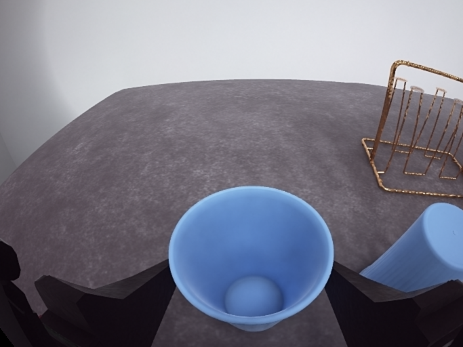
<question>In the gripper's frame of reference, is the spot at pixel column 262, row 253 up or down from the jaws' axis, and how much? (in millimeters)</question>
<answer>Down by 12 mm</answer>
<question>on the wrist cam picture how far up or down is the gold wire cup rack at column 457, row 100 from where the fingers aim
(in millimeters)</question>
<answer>Up by 130 mm</answer>
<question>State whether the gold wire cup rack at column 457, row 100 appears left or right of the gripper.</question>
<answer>Right</answer>
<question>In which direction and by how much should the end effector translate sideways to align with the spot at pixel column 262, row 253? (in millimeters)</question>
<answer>Right by 9 mm</answer>
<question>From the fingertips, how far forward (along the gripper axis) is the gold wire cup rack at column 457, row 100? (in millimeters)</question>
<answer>91 mm</answer>
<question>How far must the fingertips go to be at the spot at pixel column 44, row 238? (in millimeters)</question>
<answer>298 mm</answer>
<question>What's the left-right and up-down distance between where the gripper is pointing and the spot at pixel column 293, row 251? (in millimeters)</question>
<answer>Right by 29 mm / up by 2 mm</answer>
